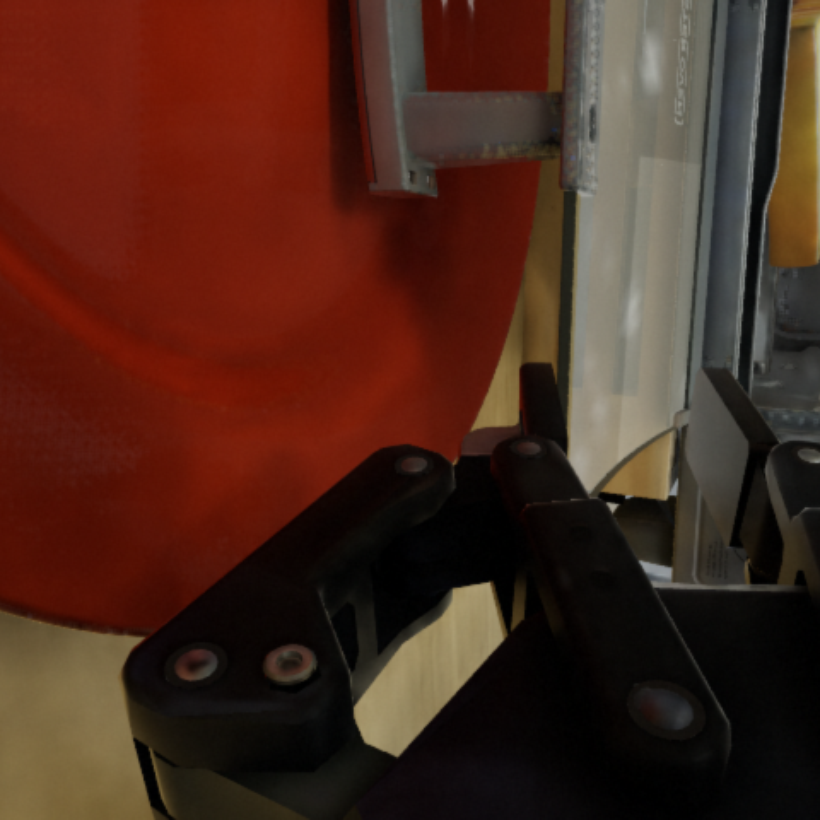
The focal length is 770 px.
planar fingertip move to the surface at (284,41): 72mm left, then 71mm up
TCP lateral offset to the surface at (508,140): 26mm left
the surface at (812,407) from fingertips, gripper axes: 106mm right, then 66mm down, then 140mm forward
the surface at (508,140) forward distance from tips along the gripper's pointing direction: 16mm
jaw tips to the surface at (284,41) forward along the approach axis: 18mm
